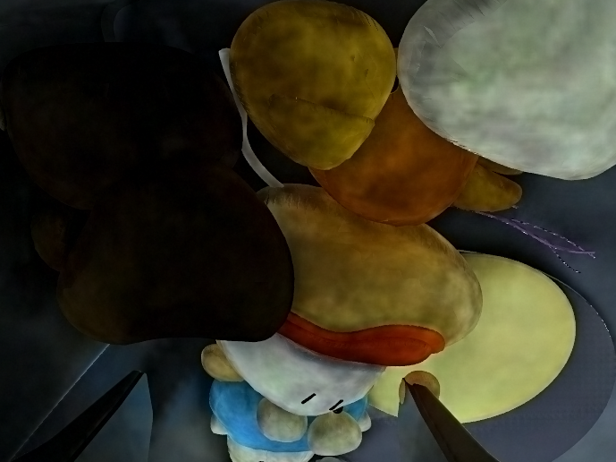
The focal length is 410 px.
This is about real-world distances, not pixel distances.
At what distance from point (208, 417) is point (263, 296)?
3.56 inches

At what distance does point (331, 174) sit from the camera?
0.061 metres

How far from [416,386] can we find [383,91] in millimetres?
54

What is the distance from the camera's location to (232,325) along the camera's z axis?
0.063 metres

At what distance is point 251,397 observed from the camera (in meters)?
0.109

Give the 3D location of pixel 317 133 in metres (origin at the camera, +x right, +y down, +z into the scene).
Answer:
(0.001, -0.010, 0.043)

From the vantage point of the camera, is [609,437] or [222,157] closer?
[222,157]

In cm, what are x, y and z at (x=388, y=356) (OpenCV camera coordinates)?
(1.4, 2.2, 6.9)

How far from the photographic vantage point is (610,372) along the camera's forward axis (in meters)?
0.106

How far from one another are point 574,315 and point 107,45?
0.413 feet

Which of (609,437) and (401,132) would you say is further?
(609,437)

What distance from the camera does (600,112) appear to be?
3.4 centimetres

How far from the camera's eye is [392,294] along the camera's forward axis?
0.068 m

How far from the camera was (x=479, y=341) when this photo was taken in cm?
10.6

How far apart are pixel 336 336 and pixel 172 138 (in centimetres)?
4.2

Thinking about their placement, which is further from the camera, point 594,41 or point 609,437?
point 609,437

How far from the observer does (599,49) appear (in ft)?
0.103

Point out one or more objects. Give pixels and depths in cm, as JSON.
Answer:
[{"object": "dark brown plush toy", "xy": [124, 129], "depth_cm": 5.2}, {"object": "yellow orange plush toy", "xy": [327, 64], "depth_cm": 4.1}]
